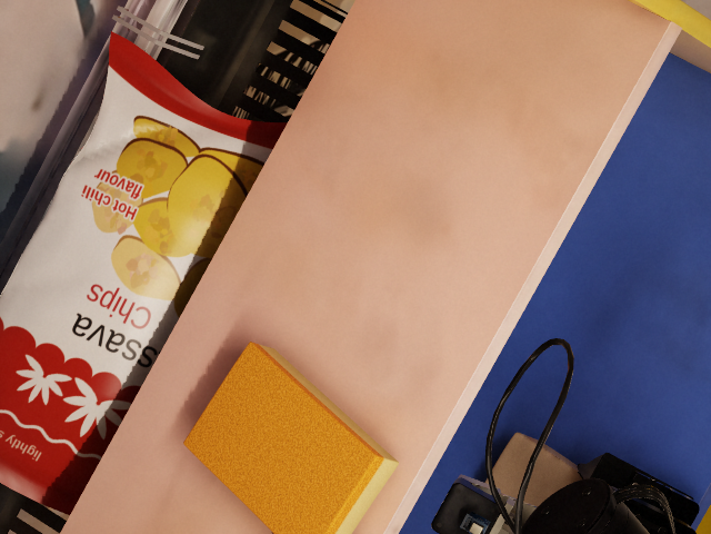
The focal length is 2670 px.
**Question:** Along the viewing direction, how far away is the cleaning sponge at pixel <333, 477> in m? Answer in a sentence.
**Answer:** The z-distance from the camera to the cleaning sponge at pixel <333, 477> is 1.4 meters.

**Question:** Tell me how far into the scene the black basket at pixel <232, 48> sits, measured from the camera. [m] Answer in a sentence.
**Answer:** The z-distance from the camera to the black basket at pixel <232, 48> is 1.6 meters.

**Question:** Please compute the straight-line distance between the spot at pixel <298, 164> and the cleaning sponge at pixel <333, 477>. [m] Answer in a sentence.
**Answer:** Measured in 3D, the distance from the spot at pixel <298, 164> to the cleaning sponge at pixel <333, 477> is 0.2 meters.

